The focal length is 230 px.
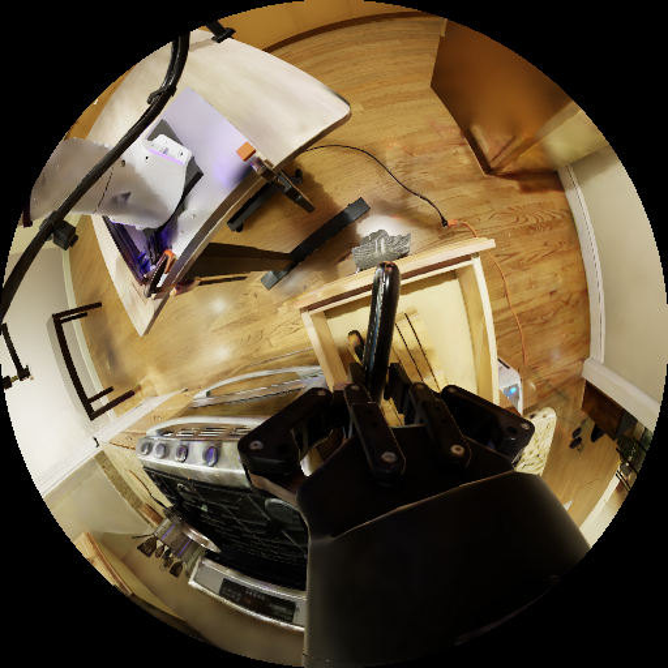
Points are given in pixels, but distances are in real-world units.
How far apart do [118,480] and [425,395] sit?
5.883 feet

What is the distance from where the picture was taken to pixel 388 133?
2.939 feet

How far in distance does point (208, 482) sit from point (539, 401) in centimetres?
187.5

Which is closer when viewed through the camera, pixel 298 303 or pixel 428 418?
pixel 428 418

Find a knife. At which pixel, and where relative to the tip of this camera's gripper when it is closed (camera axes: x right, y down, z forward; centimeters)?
(377,356), offset (-0.1, -1.5, -2.0)

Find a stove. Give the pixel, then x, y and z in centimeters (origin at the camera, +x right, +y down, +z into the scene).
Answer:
(235, 514), at (-25.6, 46.9, 43.1)

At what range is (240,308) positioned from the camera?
1.330m

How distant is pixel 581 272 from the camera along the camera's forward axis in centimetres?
85.5

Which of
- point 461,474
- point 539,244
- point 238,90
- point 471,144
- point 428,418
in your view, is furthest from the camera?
point 539,244

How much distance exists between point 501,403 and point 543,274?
1.159 meters

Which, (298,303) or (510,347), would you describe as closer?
(298,303)

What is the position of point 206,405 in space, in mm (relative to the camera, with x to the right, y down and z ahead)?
(-477, 266, 747)

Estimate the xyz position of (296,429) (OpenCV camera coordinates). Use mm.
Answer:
(-16, 41, 92)

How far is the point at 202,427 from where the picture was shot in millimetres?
552

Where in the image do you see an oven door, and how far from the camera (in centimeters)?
[262,372], 75.4 centimeters

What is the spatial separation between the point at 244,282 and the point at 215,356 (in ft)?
1.943

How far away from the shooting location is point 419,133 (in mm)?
862

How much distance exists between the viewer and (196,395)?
86.8 cm

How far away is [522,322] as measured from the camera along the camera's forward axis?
3.367ft

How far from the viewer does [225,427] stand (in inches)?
20.40
